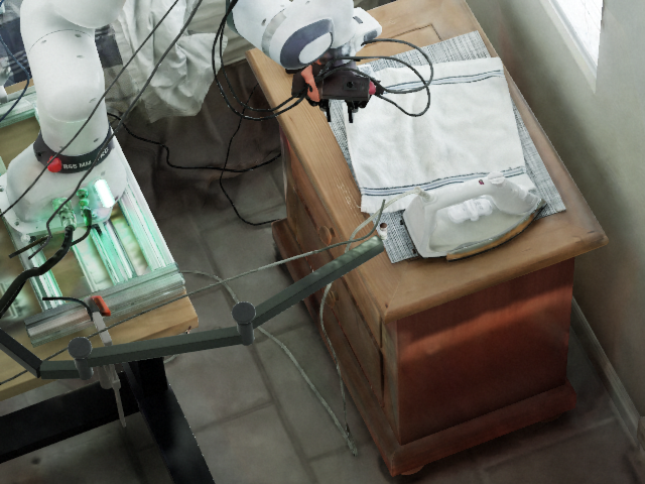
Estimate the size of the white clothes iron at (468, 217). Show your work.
Actual size ≈ 26.0 cm
Endpoints: (405, 229), (547, 202)
Size in the image = sqrt((547 - 405)^2 + (229 - 202)^2) = 145 px
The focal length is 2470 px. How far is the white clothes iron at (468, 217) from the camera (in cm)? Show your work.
Depth = focal length * actual size / size in the image = 2470 * 26.0 / 145 = 442.9 cm
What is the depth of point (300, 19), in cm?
406.4
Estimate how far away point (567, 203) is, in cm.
434.0
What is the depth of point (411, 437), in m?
4.648
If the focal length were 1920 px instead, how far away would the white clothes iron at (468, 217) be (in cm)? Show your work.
Depth = focal length * actual size / size in the image = 1920 * 26.0 / 145 = 344.3 cm
